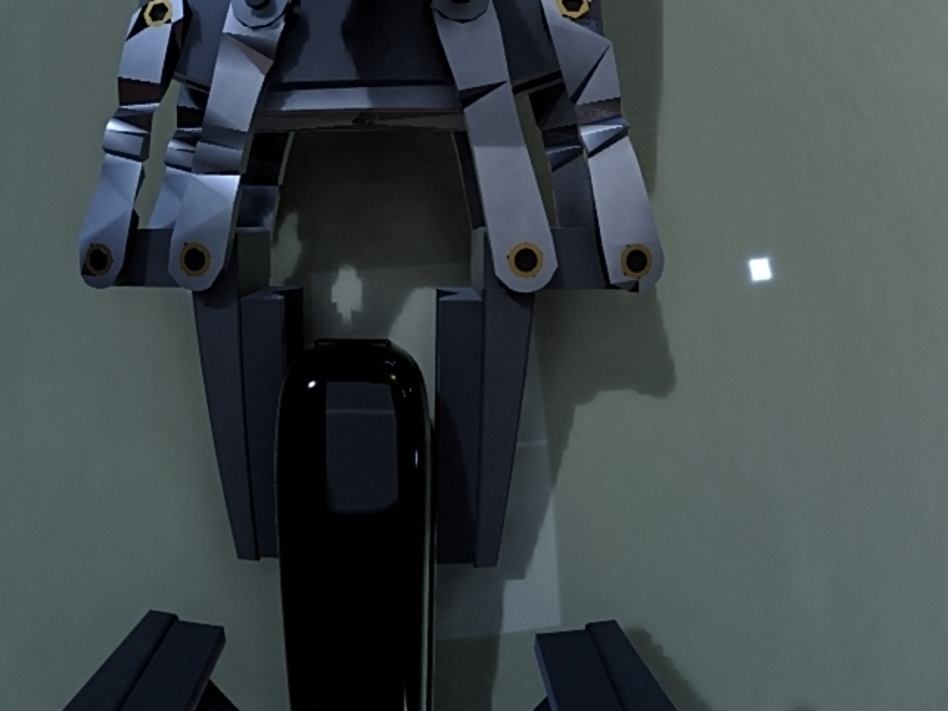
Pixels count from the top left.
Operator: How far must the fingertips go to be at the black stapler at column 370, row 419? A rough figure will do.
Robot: 4 cm.
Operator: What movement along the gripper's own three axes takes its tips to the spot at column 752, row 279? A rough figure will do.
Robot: The fingertips need to go 10 cm to the right, 5 cm up and 8 cm forward.
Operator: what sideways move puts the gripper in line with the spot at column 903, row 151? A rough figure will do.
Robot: For the spot at column 903, row 151: 19 cm to the right.
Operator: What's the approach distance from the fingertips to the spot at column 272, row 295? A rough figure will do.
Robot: 4 cm from the fingertips.
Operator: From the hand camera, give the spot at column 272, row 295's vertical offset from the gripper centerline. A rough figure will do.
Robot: Moving 5 cm up aligns it.
